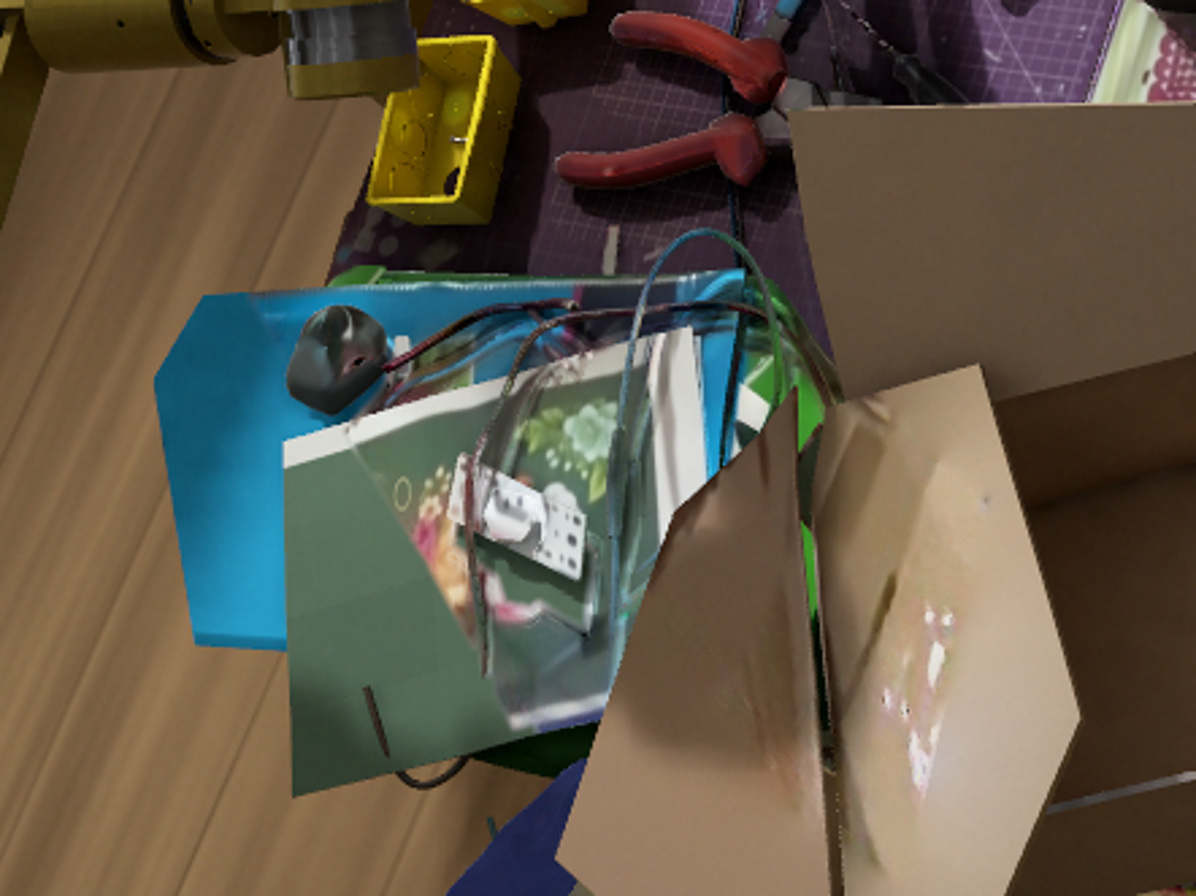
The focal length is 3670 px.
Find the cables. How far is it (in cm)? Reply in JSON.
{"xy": [618, 518], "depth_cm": 189.9}
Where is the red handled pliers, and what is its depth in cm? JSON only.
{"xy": [731, 152], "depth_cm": 200.9}
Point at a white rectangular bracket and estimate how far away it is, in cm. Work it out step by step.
Location: (566, 537)
Edges: (514, 551), (542, 495)
Size in the image = √((542 − 514)² + (551 − 495)²) = 63 px
True size ≈ 3.3 cm
Depth = focal length × true size ÷ size in the image = 3670 × 3.3 ÷ 63 = 192.2 cm
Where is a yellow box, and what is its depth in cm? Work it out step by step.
Location: (409, 136)
Edges: (423, 224), (469, 35)
Size in the image = √((469 − 423)² + (224 − 35)²) = 195 px
True size ≈ 11.2 cm
Depth = focal length × true size ÷ size in the image = 3670 × 11.2 ÷ 195 = 210.8 cm
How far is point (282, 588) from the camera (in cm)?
201.3
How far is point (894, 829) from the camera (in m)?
1.637
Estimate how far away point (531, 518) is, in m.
1.916
